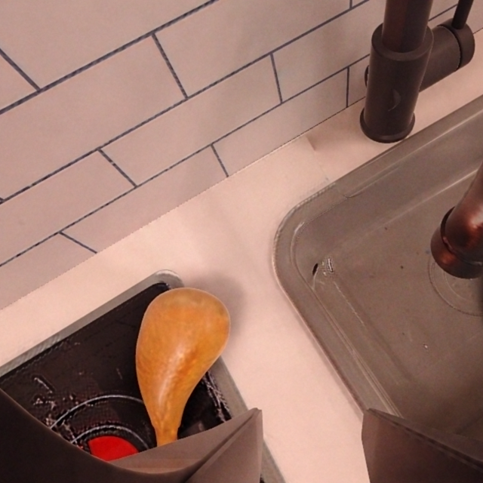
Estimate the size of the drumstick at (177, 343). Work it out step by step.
Actual size ≈ 6.0 cm
Edges: (145, 405), (205, 291)
Size in the image = √((205 - 145)² + (405 - 291)²) = 129 px
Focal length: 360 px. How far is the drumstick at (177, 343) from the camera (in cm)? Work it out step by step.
Depth = focal length · actual size / size in the image = 360 · 6.0 / 129 = 16.7 cm
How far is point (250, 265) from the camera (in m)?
0.224
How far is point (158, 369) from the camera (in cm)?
17.4
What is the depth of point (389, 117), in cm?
22.5
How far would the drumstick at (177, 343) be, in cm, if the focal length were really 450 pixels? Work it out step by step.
Depth = focal length · actual size / size in the image = 450 · 6.0 / 129 = 20.9 cm
